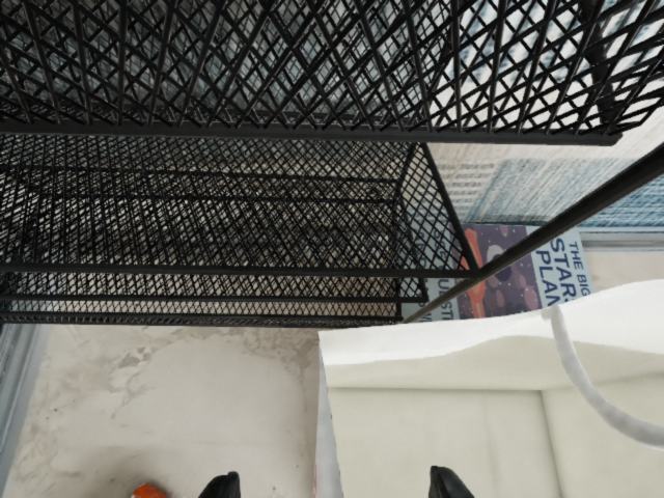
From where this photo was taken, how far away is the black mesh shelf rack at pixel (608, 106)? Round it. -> 3 in
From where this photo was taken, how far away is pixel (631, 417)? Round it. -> 3 in
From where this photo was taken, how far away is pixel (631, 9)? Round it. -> 3 in
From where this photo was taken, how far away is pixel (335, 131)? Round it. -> 3 in
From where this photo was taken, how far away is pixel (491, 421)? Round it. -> 13 in
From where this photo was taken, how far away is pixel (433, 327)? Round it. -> 5 in
